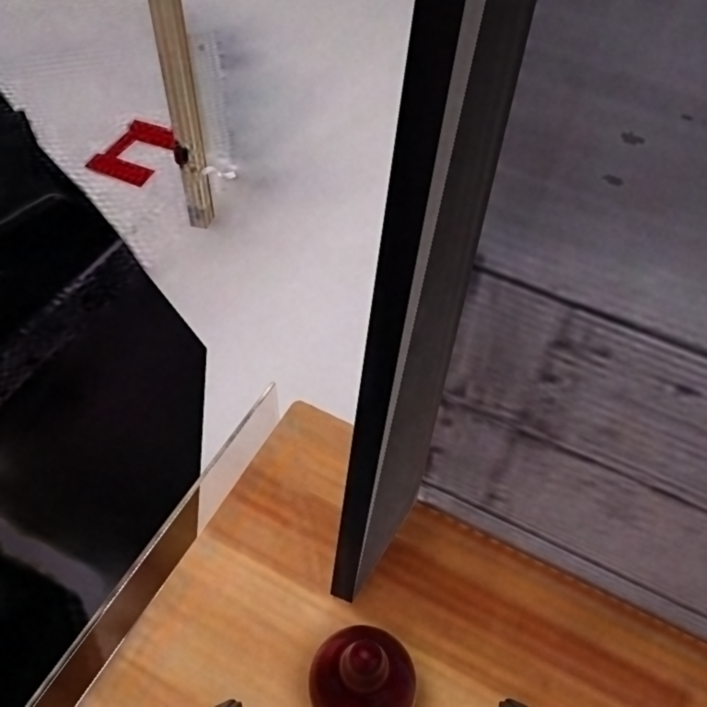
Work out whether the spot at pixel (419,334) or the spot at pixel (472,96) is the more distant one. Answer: spot at pixel (419,334)
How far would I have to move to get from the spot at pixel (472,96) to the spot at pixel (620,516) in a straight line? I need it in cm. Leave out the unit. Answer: 13.8
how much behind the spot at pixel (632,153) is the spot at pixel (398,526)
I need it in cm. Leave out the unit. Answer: 12.0
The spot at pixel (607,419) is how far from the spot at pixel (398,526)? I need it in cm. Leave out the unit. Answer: 9.3
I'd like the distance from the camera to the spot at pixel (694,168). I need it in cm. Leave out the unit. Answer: 12.1
